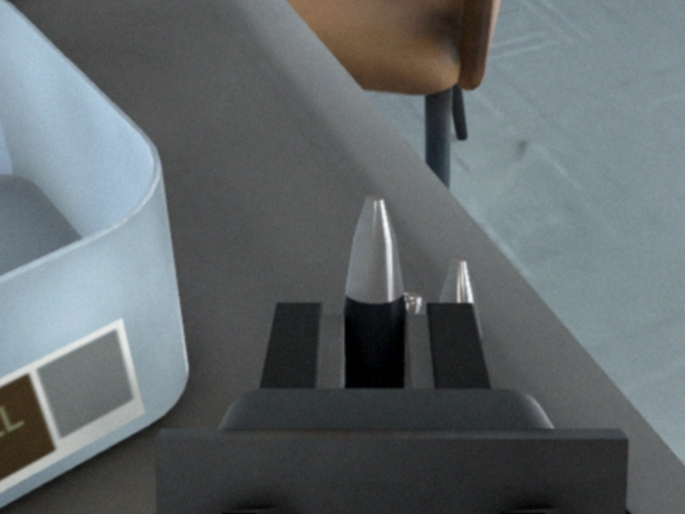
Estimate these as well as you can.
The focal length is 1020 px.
The spot at column 162, row 226 lies at roughly 27.6 cm from the camera.
The estimated depth of the spot at column 470, row 339 from the camera is 13.5 cm.
Taking depth into account, the spot at column 155, row 385 and the spot at column 126, row 246 are 5.6 cm apart.
The depth of the spot at column 126, row 371 is 28.6 cm.
